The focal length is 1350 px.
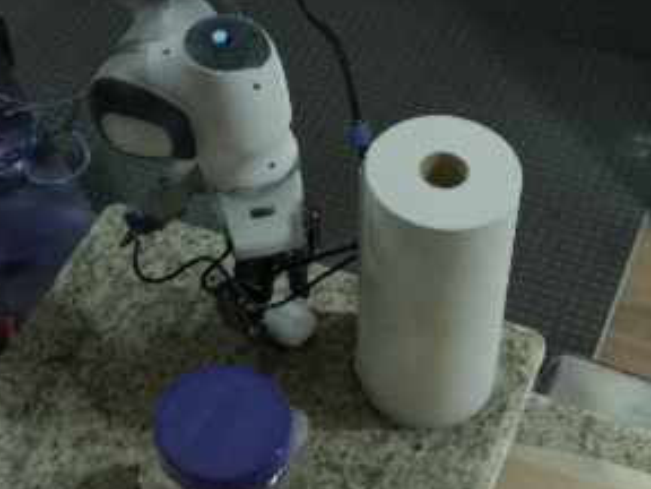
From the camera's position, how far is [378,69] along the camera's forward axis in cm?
311.7

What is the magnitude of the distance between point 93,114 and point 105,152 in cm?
179.8

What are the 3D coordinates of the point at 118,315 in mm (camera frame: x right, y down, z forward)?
(-213, 73, 1386)

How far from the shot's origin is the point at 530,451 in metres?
1.373

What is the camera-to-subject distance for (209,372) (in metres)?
1.120

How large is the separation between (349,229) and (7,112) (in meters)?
1.010

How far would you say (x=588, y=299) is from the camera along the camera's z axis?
264.8cm

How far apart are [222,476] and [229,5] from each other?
1.413ft

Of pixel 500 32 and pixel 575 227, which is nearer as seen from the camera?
pixel 575 227

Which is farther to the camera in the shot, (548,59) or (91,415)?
(548,59)

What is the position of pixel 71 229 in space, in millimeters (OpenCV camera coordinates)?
(-336, -19, 1781)

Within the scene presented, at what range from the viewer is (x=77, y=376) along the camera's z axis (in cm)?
133.4

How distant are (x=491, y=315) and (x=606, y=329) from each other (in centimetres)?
146.4

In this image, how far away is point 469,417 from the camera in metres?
1.293

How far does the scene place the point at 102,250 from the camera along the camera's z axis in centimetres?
144.7

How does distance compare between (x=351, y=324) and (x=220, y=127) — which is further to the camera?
(x=351, y=324)

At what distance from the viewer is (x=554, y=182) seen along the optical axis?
2.865 metres
